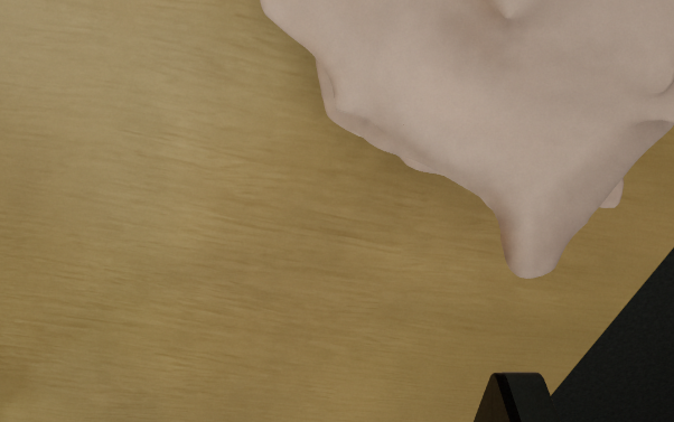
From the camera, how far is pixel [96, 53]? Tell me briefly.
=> Somewhere near 26.5 cm.
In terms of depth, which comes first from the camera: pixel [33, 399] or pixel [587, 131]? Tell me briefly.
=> Pixel [587, 131] is closest.
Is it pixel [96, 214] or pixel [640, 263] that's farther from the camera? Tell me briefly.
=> pixel [640, 263]
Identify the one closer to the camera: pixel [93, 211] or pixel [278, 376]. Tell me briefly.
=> Pixel [93, 211].
